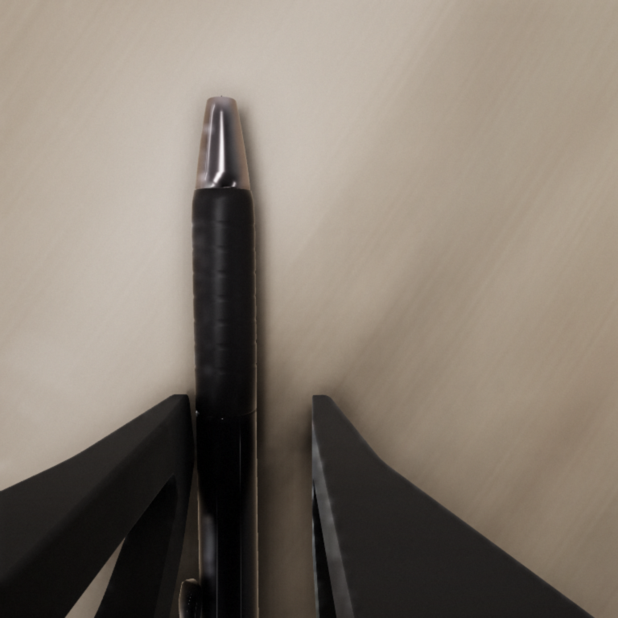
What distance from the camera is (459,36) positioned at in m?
0.107

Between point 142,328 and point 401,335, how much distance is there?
0.157 ft

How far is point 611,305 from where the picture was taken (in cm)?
11.2

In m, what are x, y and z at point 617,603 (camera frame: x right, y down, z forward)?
(0.059, 0.057, 0.117)

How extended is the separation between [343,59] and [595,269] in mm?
59

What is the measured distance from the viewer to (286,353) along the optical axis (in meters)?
0.113

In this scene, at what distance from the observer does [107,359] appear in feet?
0.371

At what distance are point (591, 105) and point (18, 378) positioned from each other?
0.379 ft

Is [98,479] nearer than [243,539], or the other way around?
[98,479]

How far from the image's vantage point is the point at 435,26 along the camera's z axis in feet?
0.352

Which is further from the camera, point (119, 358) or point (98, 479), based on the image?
point (119, 358)

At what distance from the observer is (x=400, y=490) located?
0.064 metres

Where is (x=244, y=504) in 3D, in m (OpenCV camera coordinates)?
(-0.011, 0.034, 0.106)

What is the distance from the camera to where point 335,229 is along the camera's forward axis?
0.111 meters

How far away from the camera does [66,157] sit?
0.359 ft

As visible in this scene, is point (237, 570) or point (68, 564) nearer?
point (68, 564)

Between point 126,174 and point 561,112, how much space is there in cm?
7.8
